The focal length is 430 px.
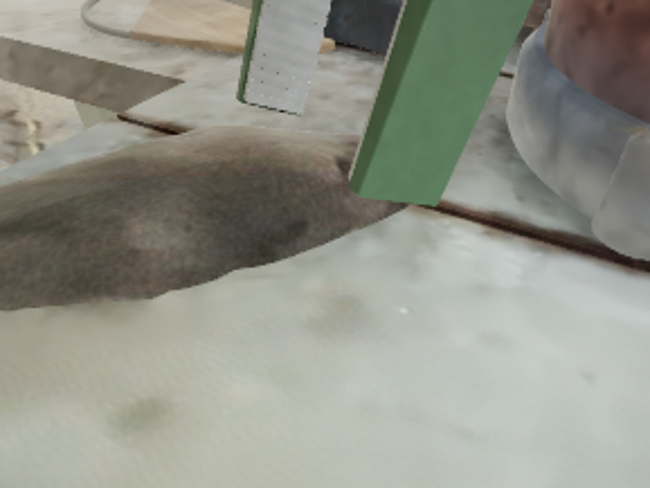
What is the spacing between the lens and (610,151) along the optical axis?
0.17m

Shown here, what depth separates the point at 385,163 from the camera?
86mm

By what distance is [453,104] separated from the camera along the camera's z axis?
85mm

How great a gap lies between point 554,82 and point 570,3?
34mm

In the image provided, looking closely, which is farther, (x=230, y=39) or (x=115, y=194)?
(x=230, y=39)

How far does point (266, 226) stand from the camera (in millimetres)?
177

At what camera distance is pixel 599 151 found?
0.17 m

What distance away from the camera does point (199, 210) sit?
6.99 inches

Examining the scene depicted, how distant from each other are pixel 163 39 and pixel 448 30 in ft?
1.14

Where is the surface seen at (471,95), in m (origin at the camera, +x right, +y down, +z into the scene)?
(0.030, -0.031, 0.086)

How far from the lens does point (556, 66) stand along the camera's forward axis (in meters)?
0.20

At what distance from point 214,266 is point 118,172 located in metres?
0.07

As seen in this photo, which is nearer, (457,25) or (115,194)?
(457,25)

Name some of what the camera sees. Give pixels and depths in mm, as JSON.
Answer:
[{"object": "light brown board", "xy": [181, 12], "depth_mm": 411}, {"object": "dark brown rag", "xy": [196, 237], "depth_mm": 171}]

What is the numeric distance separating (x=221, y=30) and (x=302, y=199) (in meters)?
0.26

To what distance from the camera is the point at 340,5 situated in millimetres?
344

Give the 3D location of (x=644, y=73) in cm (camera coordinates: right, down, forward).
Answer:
(12.2, -6.6, 15.5)

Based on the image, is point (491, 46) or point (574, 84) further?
point (574, 84)
